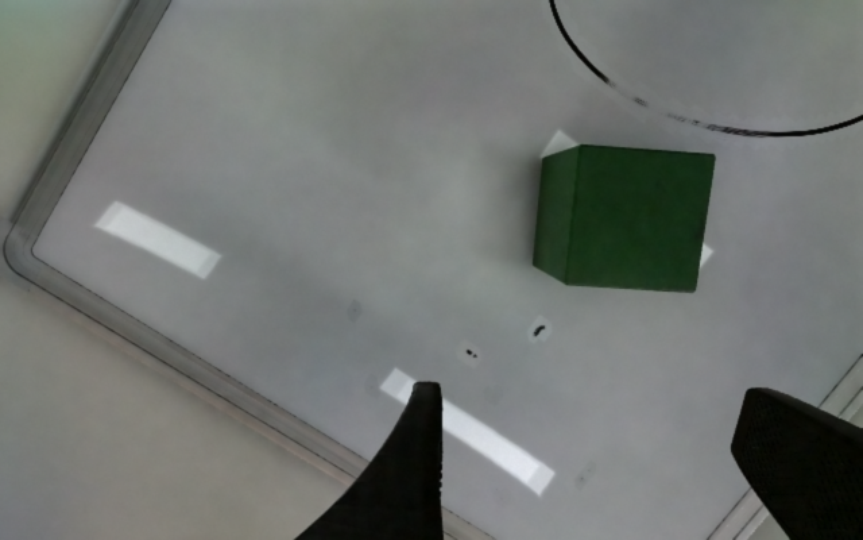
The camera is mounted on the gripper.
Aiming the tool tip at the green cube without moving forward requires 38 mm right and 45 mm up.
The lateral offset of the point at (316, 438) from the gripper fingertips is 98 mm left.
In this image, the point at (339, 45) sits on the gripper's left.
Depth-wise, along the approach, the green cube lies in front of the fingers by 63 mm.
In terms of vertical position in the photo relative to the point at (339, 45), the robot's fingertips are further down.
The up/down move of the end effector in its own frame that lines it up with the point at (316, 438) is 82 mm down.
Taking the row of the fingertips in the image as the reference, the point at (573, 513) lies below it.
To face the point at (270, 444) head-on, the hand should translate 127 mm left and 96 mm down.
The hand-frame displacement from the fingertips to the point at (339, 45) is 80 mm left, 101 mm up and 124 mm forward.
